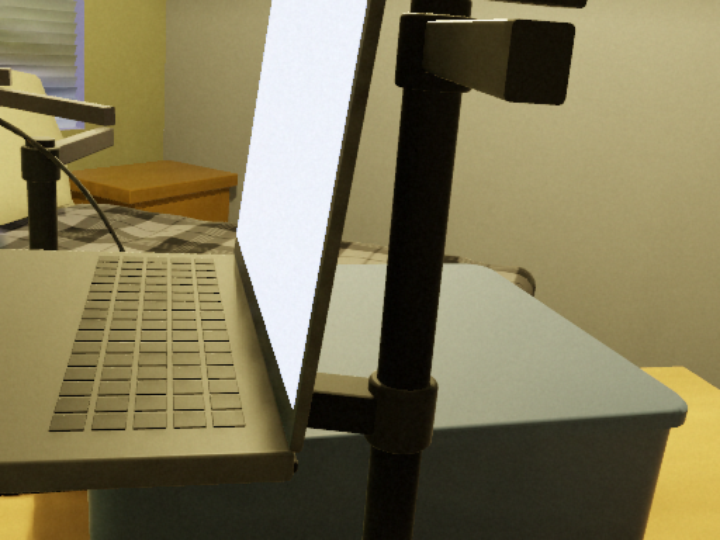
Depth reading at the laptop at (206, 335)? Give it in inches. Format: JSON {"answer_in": 19.0}
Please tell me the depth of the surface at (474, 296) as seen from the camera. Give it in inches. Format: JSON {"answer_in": 36.3}
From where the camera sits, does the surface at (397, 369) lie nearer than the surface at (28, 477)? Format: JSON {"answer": false}
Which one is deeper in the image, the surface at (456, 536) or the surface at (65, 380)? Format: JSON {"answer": "surface at (456, 536)"}
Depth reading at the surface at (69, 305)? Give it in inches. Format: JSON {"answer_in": 20.2}
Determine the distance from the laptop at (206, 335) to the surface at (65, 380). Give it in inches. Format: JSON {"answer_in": 3.8}
